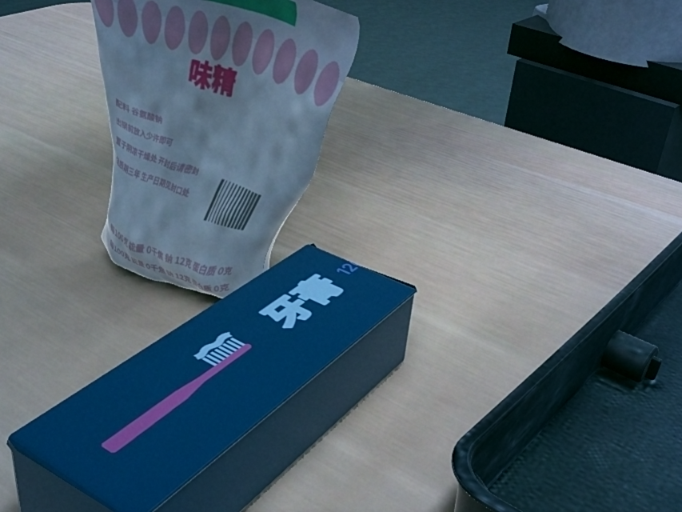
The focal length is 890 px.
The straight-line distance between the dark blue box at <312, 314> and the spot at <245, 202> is 2.7 inches.
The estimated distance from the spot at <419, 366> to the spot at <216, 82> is 5.8 inches.
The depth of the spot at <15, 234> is 17.6 inches.
